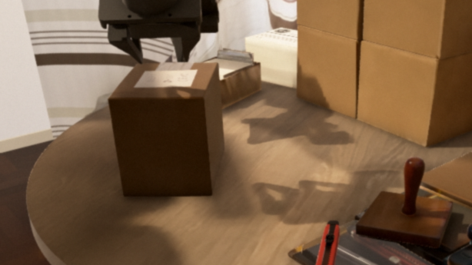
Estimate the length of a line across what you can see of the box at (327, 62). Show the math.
Actual span ~ 12.6 cm
Edges: (324, 107), (330, 33)
Span in pixels = sqrt((330 - 324)**2 + (107 - 33)**2) = 74 px
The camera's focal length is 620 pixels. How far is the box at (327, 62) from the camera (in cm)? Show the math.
Distance = focal length * actual span / span in pixels = 620 * 12.6 / 74 = 105.6 cm
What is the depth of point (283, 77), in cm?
115.1
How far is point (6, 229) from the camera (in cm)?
221.5
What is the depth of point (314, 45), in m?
1.016
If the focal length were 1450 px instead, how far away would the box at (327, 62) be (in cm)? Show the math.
Distance = focal length * actual span / span in pixels = 1450 * 12.6 / 74 = 246.9 cm
